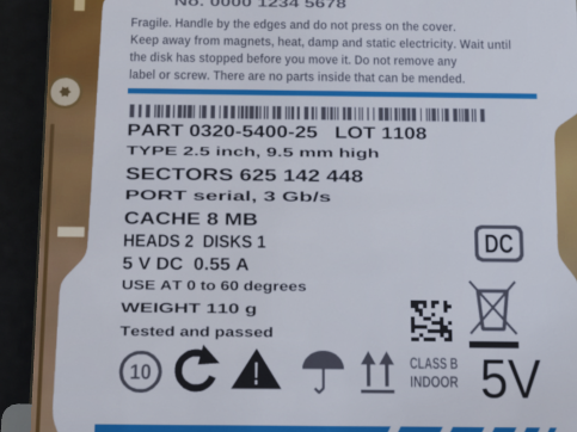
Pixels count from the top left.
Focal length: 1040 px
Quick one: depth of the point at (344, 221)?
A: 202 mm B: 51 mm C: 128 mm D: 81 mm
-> C
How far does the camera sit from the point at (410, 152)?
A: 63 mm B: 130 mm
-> B
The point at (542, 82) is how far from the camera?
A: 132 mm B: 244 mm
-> A
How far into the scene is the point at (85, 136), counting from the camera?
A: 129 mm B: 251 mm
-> A
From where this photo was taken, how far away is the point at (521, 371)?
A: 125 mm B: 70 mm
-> A
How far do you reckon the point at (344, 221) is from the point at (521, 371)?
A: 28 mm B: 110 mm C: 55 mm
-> A
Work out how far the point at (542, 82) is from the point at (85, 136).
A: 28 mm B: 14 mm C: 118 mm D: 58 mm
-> D
